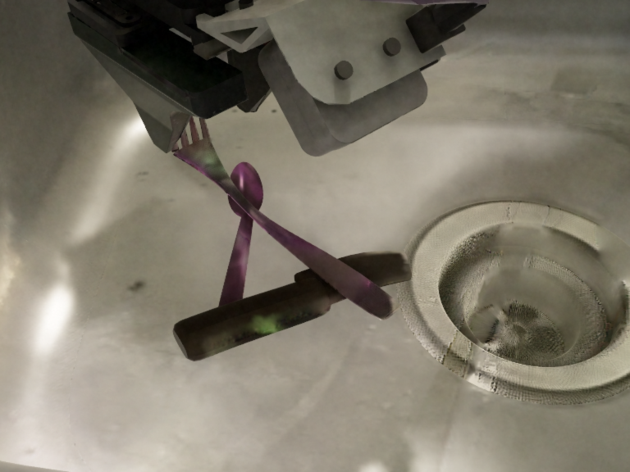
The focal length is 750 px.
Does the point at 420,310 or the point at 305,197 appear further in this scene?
the point at 305,197

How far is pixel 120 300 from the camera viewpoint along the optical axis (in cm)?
34.4

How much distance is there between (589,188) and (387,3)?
0.211 metres

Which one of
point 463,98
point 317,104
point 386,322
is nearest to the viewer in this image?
point 317,104

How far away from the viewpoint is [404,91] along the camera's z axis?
24.6 cm

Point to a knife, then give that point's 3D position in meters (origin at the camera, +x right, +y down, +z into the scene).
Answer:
[226, 324], at (-0.038, 0.038, 0.321)

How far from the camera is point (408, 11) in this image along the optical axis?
0.246m

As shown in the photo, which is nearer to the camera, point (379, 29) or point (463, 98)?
point (379, 29)

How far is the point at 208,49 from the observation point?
0.263 meters

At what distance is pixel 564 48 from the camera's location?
45.1 cm

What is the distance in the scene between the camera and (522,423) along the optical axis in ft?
1.003

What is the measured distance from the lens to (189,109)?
0.885 feet

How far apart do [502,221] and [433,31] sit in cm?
17.4

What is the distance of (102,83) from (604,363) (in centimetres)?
30.1

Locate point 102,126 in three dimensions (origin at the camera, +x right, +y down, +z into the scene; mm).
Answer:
(-118, -61, 418)

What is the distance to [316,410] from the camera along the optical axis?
1.010 feet

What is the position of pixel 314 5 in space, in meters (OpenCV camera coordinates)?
(0.000, -0.071, 0.231)

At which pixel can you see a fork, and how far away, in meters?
(358,283), 0.338 meters

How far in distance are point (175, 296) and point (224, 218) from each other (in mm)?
56
